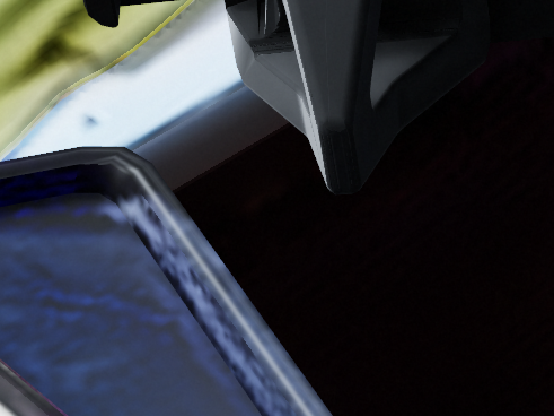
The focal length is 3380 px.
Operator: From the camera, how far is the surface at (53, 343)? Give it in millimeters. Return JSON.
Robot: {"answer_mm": 516}
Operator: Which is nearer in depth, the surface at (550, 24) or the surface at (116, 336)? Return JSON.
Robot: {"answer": "surface at (116, 336)"}
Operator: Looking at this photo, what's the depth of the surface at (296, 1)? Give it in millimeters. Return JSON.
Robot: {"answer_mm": 535}
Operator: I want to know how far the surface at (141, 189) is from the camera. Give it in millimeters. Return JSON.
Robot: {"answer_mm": 532}
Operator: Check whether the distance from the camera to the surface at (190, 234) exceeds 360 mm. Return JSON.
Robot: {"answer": true}
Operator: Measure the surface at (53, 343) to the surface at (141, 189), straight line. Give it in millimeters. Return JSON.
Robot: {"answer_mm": 31}
